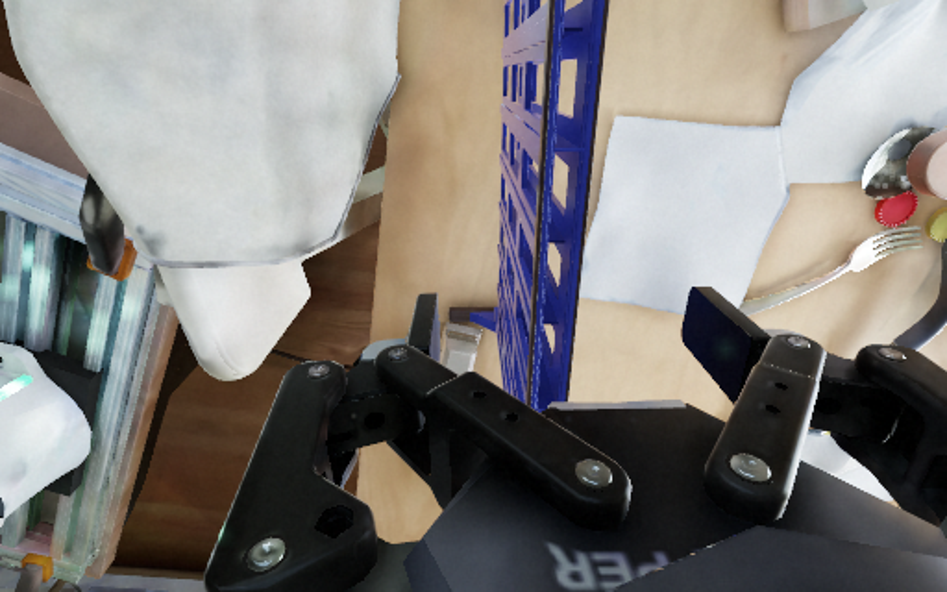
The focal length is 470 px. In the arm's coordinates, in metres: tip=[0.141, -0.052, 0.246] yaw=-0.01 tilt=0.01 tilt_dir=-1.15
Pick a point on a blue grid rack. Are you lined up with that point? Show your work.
Blue grid rack: at (526, 283)
Where the gripper would land: (509, 184)
Offset right in the picture ≈ -0.007 m, after correcting for the viewing angle (in raw pixels, the point is right of the landing spot)
Offset up in the picture ≈ -0.008 m
Picture right, in the arm's axes = (cos(yaw), sin(yaw)) = (cos(-0.01), sin(-0.01)) = (1.000, -0.010)
Picture up, in the arm's axes = (-sin(yaw), cos(yaw)) = (0.010, 1.000)
Move = offset right * picture right + offset up * picture up = -0.007 * (1.000, -0.010) + (-0.008) * (0.010, 1.000) = (-0.007, -0.008) m
Target = tip + move = (0.141, -0.052) + (-0.007, -0.008) = (0.134, -0.060) m
Distance to move = sqrt((-0.007)^2 + (-0.008)^2) = 0.011 m
Lined up (within 0.02 m)? 0.011 < 0.02, so yes
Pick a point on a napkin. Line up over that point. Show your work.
Napkin: at (648, 215)
Where the gripper would land: (509, 184)
Offset right in the picture ≈ 0.125 m
Offset up in the picture ≈ -0.039 m
Picture right, in the arm's axes = (cos(yaw), sin(yaw)) = (cos(-0.01), sin(-0.01)) = (1.000, -0.010)
Picture up, in the arm's axes = (-sin(yaw), cos(yaw)) = (0.010, 1.000)
Move = offset right * picture right + offset up * picture up = 0.125 * (1.000, -0.010) + (-0.039) * (0.010, 1.000) = (0.125, -0.040) m
Target = tip + move = (0.141, -0.052) + (0.125, -0.040) = (0.266, -0.092) m
Distance to move = sqrt(0.125^2 + (-0.040)^2) = 0.131 m
Lined up before the move (within 0.02 m)? 0.131 >= 0.02, so no
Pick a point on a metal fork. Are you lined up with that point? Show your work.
Metal fork: at (864, 250)
Where the gripper would land: (509, 184)
Offset right in the picture ≈ 0.328 m
Offset up in the picture ≈ -0.077 m
Picture right, in the arm's axes = (cos(yaw), sin(yaw)) = (cos(-0.01), sin(-0.01)) = (1.000, -0.010)
Picture up, in the arm's axes = (-sin(yaw), cos(yaw)) = (0.010, 1.000)
Move = offset right * picture right + offset up * picture up = 0.328 * (1.000, -0.010) + (-0.077) * (0.010, 1.000) = (0.327, -0.080) m
Target = tip + move = (0.141, -0.052) + (0.327, -0.080) = (0.468, -0.132) m
Distance to move = sqrt(0.327^2 + (-0.080)^2) = 0.337 m
Lined up (within 0.02 m)? 0.337 >= 0.02, so no
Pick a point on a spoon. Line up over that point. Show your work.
Spoon: at (877, 185)
Where the gripper would land: (509, 184)
Offset right in the picture ≈ 0.312 m
Offset up in the picture ≈ -0.016 m
Picture right, in the arm's axes = (cos(yaw), sin(yaw)) = (cos(-0.01), sin(-0.01)) = (1.000, -0.010)
Picture up, in the arm's axes = (-sin(yaw), cos(yaw)) = (0.010, 1.000)
Move = offset right * picture right + offset up * picture up = 0.312 * (1.000, -0.010) + (-0.016) * (0.010, 1.000) = (0.312, -0.019) m
Target = tip + move = (0.141, -0.052) + (0.312, -0.019) = (0.453, -0.071) m
Distance to move = sqrt(0.312^2 + (-0.019)^2) = 0.313 m
Lined up before the move (within 0.02 m)? 0.313 >= 0.02, so no
